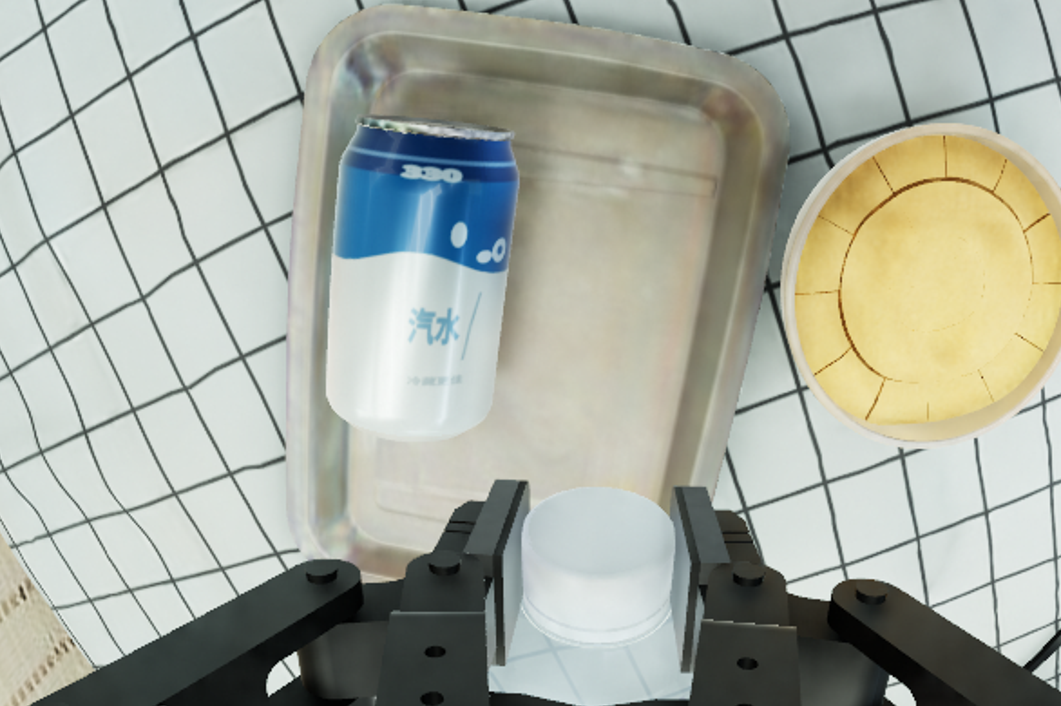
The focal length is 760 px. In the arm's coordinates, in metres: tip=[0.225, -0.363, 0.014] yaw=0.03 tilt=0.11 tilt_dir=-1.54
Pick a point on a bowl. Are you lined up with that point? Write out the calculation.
Bowl: at (810, 212)
Where the gripper would land: (599, 519)
Offset right in the image ≈ 0.064 m
Offset up in the image ≈ 0.054 m
Image right, in the arm's axes = (cos(yaw), sin(yaw)) = (cos(0.03), sin(0.03)) = (1.000, 0.030)
Image up, in the arm's axes = (-sin(yaw), cos(yaw)) = (-0.030, 1.000)
Move = offset right · image right + offset up · image up = 0.064 · (1.000, 0.030) + 0.054 · (-0.030, 1.000) = (0.062, 0.056) m
Target = tip + move = (0.225, -0.363) + (0.062, 0.056) = (0.287, -0.307) m
Length of the move = √(0.062² + 0.056²) = 0.084 m
Lined up (within 0.02 m)? 0.084 ≥ 0.02, so no
